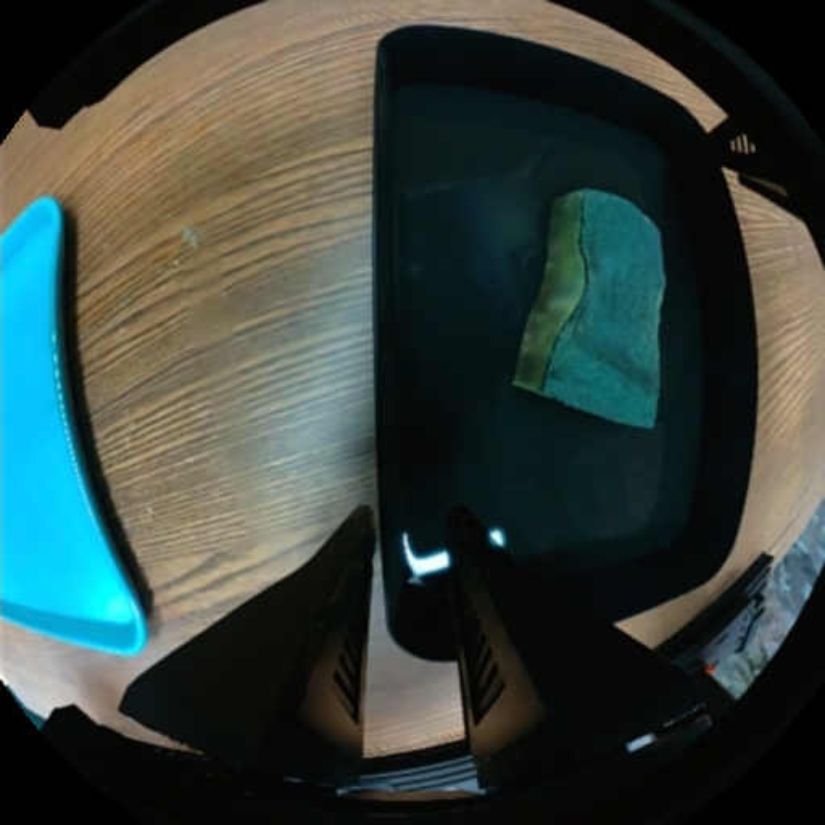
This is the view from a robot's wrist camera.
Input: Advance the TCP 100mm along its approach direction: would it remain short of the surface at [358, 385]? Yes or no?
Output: No.
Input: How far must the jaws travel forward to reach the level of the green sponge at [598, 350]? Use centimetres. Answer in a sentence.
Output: Along where the gripper points, the separation between its tips and the green sponge at [598, 350] is 3.8cm.
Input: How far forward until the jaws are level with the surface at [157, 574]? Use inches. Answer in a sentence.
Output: The approach-axis offset between the TCP and the surface at [157, 574] is 0.5in.
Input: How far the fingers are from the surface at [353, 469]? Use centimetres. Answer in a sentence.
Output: The surface at [353, 469] lies roughly 4.8cm from the fingertips.
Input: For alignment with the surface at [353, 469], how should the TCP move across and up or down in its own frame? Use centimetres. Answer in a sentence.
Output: Aligning the claw with the surface at [353, 469] in the gripper's frame takes 2.3cm left and 1.0cm down.
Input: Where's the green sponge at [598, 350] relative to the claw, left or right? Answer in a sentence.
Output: Relative to the end effector, the green sponge at [598, 350] falls on the right.
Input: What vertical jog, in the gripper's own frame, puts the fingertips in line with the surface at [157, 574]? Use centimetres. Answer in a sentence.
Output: In the gripper's frame, the vertical correction needed to align with the surface at [157, 574] is 6.8cm down.
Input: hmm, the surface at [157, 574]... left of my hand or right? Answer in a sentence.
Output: In this image, the surface at [157, 574] sits on the gripper's left.
